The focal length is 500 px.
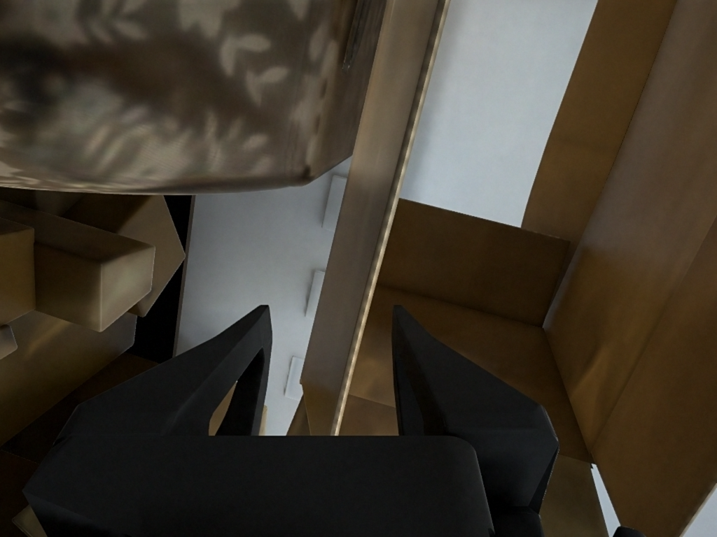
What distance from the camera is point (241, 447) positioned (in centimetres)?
8.1

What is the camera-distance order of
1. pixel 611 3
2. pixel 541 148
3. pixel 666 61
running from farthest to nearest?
pixel 541 148, pixel 611 3, pixel 666 61

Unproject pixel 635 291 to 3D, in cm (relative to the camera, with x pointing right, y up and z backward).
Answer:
(19.0, -1.6, -34.3)

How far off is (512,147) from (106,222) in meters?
0.543

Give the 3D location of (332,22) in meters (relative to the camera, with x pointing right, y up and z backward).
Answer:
(-0.012, 0.119, -0.241)

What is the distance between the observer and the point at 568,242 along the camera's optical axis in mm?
490

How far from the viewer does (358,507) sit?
0.073m

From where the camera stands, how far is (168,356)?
3.085ft

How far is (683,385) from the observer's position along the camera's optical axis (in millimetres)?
262

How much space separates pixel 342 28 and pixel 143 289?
1.246 feet

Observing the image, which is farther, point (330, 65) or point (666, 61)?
point (666, 61)

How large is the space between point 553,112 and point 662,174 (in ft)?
1.220

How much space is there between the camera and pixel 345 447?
8.1 centimetres

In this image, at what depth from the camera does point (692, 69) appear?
35.3cm

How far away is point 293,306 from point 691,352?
66.9 centimetres

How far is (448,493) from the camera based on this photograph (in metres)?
0.073

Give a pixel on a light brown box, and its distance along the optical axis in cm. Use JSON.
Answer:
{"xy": [85, 273], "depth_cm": 45.4}

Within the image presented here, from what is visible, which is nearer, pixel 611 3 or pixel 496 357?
pixel 496 357
